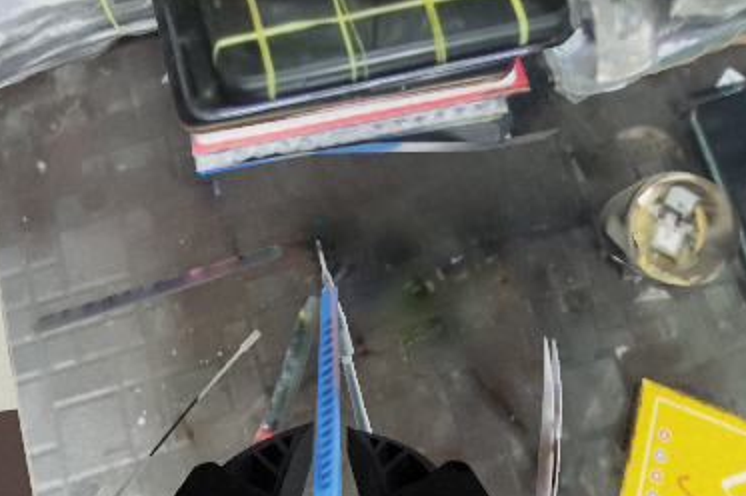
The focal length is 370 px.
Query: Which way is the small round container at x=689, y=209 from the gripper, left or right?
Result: right
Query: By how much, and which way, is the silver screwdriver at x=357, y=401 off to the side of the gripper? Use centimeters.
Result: 1.3 right
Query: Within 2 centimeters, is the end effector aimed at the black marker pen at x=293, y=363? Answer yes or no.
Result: no
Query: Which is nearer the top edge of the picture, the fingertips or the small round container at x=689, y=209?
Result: the small round container at x=689, y=209
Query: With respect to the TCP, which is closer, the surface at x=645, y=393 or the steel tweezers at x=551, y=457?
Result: steel tweezers at x=551, y=457
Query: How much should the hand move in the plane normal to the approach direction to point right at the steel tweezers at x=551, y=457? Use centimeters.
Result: 11.1 right / 2.2 down
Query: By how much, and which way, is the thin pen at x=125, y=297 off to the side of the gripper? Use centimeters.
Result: 11.1 left
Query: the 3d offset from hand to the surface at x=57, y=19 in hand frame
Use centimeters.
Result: 14.5 left / 20.4 up / 0.8 forward
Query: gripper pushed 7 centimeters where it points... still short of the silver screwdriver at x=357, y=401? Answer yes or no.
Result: no
